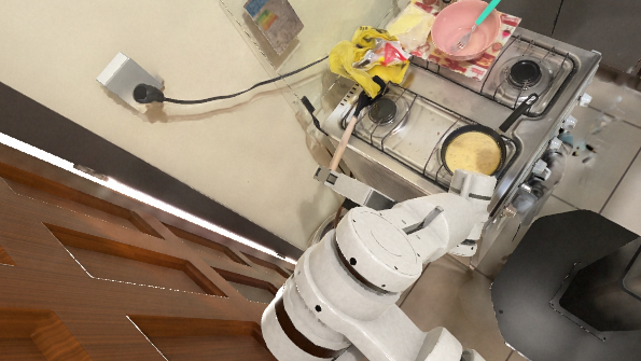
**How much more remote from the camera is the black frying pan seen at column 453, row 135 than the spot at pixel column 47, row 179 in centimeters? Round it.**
26 cm

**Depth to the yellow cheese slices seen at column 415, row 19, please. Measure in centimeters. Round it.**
102 cm

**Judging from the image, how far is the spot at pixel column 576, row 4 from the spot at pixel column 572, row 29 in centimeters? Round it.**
12 cm

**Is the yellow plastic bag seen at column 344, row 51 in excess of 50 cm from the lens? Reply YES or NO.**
YES

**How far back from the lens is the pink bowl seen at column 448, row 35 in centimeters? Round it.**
98 cm

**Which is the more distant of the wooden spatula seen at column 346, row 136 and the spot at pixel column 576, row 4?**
the spot at pixel column 576, row 4

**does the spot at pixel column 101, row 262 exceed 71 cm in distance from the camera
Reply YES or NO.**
NO

